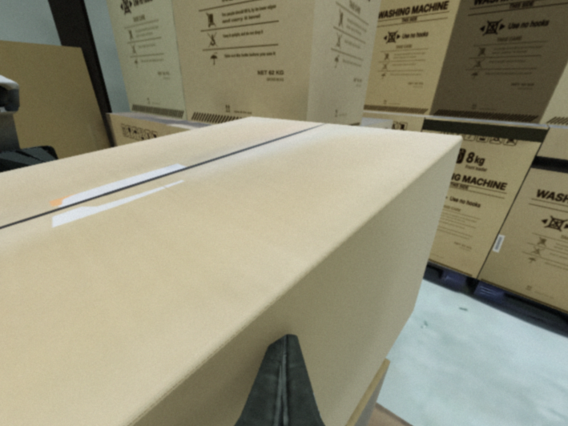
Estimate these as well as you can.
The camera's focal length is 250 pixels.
The appliance carton at x=160, y=84 has a depth from the camera of 1352 millimetres.
The offset in depth of point x=101, y=178 relative to point x=293, y=295 is 100 millimetres.
The range from the camera to point x=131, y=22 is 1335 millimetres.
